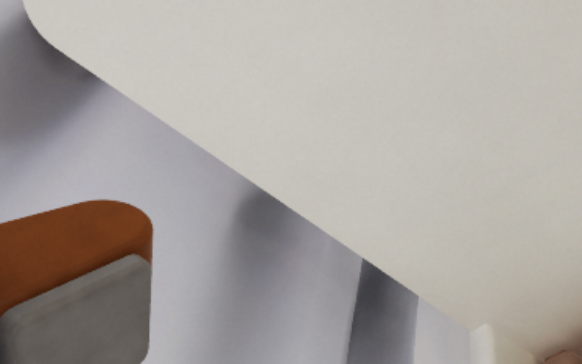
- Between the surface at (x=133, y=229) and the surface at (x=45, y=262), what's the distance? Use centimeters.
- About 1.5 cm, straight-line.
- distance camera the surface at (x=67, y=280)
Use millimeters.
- Approximately 89 mm.
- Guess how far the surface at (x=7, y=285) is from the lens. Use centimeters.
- It's about 8.5 cm away.
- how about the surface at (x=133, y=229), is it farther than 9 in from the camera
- No.
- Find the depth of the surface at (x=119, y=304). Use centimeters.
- Maybe 9.5 cm.
